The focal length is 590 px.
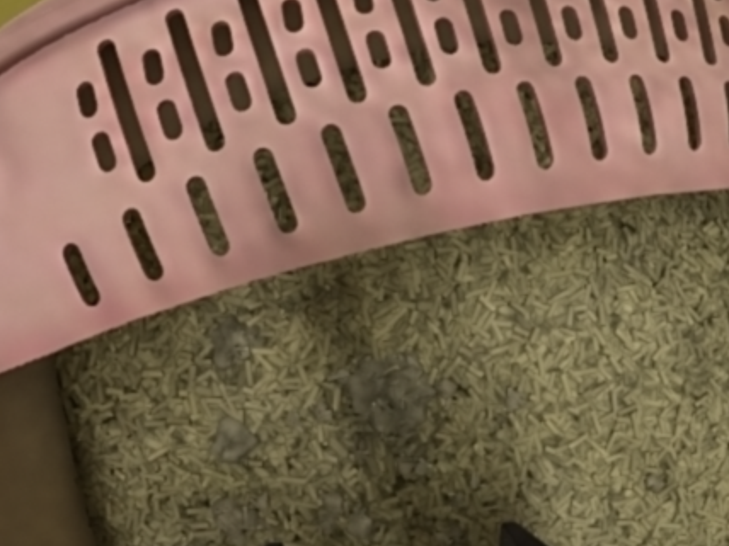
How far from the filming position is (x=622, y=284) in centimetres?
18.7

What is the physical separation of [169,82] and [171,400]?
10.7 cm

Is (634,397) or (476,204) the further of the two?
(634,397)

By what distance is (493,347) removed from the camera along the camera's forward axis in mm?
183

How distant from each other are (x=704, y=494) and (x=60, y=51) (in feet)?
0.790

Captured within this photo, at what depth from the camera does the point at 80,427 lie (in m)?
0.176

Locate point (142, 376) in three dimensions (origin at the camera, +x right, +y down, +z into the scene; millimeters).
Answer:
(-71, 32, 178)

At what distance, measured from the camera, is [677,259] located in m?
0.188

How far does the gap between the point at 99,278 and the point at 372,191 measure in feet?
0.182

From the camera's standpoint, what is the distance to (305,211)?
111 mm

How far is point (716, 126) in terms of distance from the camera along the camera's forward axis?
0.384 ft

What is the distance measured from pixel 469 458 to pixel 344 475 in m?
0.040

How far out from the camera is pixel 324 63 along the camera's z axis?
4.30 inches

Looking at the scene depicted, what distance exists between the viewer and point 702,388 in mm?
187

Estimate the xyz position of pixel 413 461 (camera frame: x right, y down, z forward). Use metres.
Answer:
(0.015, 0.059, 0.177)

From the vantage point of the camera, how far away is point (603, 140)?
0.116 m

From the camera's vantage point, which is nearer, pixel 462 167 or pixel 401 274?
pixel 462 167

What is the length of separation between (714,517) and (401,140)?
0.181 meters

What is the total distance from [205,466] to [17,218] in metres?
0.104

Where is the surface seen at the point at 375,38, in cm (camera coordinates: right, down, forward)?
(0.3, -7.3, 17.4)
